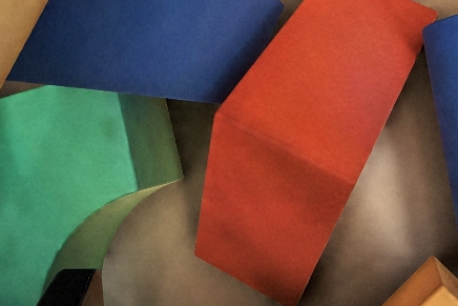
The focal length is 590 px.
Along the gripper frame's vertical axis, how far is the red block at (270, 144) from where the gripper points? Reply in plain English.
Go 1.3 cm up.

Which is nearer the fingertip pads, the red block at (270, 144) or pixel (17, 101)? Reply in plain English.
The red block at (270, 144).

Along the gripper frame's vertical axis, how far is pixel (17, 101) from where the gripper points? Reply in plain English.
The gripper should go 1.3 cm up.

